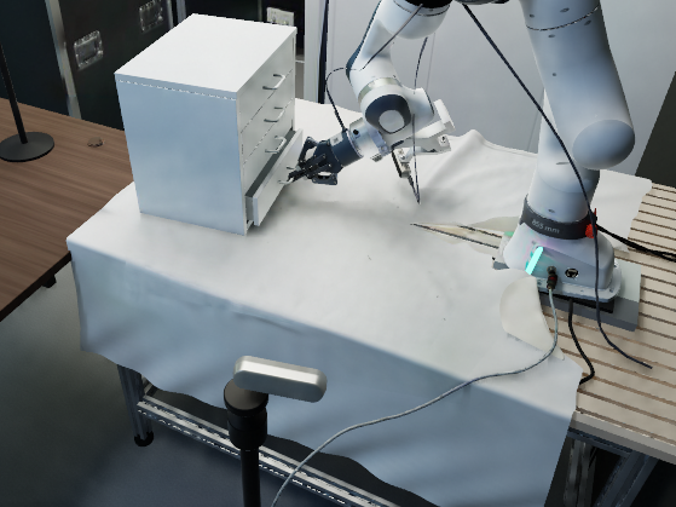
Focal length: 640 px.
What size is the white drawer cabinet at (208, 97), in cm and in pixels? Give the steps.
True size ≈ 50.5 cm
Endpoints: (202, 14), (218, 229)
Size in pixels = sqrt((218 - 202)^2 + (229 - 14)^2) = 216 px
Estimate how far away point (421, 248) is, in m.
1.38
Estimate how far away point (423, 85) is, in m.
2.36
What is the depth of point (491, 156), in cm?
167.4
